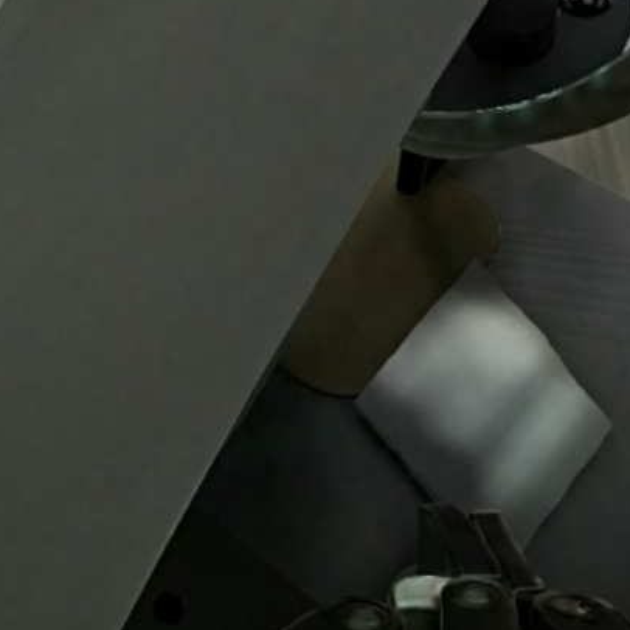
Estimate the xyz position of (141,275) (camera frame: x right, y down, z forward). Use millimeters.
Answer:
(-8, -2, 35)

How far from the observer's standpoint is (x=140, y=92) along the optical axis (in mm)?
30

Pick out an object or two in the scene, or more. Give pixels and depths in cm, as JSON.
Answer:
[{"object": "white rectangular sheet", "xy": [477, 415], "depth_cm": 18.9}]

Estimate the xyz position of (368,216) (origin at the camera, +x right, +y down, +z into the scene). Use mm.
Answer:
(15, -28, 224)

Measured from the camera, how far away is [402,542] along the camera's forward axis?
175 mm

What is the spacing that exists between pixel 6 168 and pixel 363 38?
1.7cm

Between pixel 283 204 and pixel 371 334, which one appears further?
pixel 371 334

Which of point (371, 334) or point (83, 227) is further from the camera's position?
point (371, 334)

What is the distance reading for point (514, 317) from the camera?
203 mm

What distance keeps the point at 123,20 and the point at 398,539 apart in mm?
162

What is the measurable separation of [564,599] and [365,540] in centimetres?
6.1

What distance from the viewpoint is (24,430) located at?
1.35 inches

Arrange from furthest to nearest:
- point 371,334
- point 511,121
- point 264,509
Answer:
point 371,334
point 264,509
point 511,121

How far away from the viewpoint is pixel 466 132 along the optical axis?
0.448 ft

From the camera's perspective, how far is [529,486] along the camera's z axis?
0.18 metres

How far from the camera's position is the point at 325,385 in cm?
19.5

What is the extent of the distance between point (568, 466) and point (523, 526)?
0.02 metres

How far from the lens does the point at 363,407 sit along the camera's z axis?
19.0 centimetres
